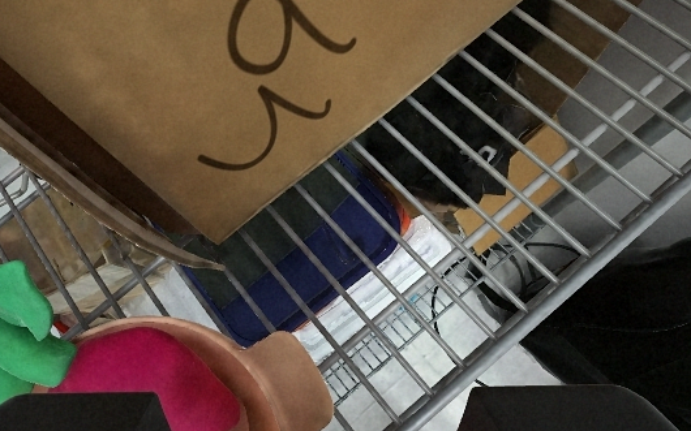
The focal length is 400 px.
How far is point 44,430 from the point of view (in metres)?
0.04

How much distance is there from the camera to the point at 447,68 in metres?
0.62

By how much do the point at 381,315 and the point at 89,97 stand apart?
0.15 meters

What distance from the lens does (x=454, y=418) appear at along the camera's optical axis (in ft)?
2.74

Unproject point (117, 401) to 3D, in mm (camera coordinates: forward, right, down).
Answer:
(43, -27, 22)

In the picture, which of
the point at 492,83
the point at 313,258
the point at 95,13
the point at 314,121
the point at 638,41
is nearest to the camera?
the point at 95,13

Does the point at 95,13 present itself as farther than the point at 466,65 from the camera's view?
No

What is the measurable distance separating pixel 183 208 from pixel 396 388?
815mm

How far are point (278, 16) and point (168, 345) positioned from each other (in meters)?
0.12

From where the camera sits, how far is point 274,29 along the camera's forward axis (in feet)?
0.42

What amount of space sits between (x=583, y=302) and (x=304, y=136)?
624mm

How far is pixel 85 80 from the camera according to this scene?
0.09 metres

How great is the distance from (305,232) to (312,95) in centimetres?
43.5

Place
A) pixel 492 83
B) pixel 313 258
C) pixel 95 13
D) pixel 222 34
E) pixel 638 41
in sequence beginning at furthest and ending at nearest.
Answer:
pixel 492 83 → pixel 638 41 → pixel 313 258 → pixel 222 34 → pixel 95 13

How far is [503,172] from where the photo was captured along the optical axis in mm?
597

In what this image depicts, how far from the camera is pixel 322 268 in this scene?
206 millimetres

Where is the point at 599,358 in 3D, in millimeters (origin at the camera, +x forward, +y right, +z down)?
(670, 395, 231)

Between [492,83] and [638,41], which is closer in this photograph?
[638,41]

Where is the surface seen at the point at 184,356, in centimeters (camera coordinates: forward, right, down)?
(14.5, -6.3, 5.5)

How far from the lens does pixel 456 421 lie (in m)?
0.83

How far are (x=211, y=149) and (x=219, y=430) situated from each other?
11.7cm

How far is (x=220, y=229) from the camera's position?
194 millimetres
